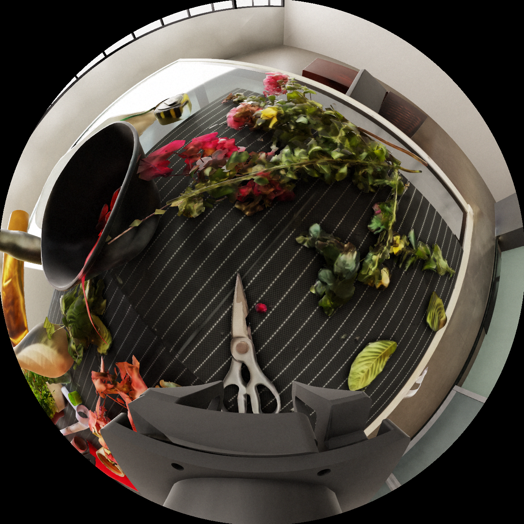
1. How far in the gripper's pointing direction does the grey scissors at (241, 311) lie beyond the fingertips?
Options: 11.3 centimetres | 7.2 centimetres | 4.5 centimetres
7.2 centimetres
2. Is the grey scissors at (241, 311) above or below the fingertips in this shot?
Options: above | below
above
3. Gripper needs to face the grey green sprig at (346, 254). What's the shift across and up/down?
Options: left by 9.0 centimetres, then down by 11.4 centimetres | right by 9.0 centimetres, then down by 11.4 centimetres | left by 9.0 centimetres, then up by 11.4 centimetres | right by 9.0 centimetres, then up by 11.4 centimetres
right by 9.0 centimetres, then up by 11.4 centimetres
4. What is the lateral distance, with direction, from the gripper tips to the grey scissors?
left by 2.0 centimetres
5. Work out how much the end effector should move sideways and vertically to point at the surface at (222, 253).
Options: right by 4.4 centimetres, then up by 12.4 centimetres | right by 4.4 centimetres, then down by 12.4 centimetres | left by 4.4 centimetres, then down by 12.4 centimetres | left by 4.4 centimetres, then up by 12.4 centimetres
left by 4.4 centimetres, then up by 12.4 centimetres
